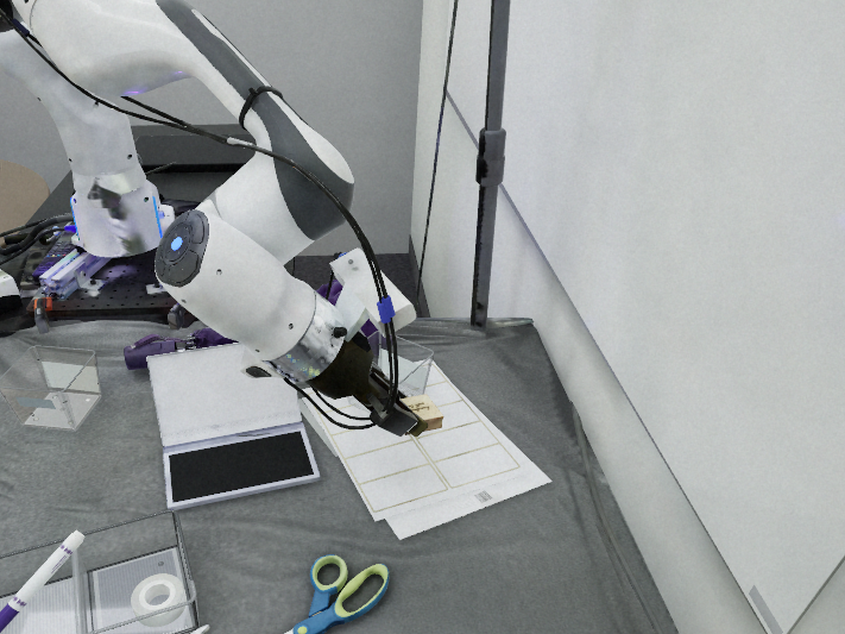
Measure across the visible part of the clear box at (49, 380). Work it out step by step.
Real span: about 12.1 cm
Endpoints: (45, 429), (52, 346)
Span in pixels = sqrt((52 - 45)^2 + (429 - 346)^2) = 83 px
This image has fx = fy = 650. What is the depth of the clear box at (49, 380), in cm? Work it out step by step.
Depth = focal length * real span / span in pixels = 650 * 12.1 / 83 = 94.8 cm
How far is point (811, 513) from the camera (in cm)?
47.6
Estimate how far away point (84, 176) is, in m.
1.087
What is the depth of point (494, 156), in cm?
92.0
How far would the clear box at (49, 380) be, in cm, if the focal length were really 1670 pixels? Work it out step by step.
Depth = focal length * real span / span in pixels = 1670 * 12.1 / 83 = 243.5 cm
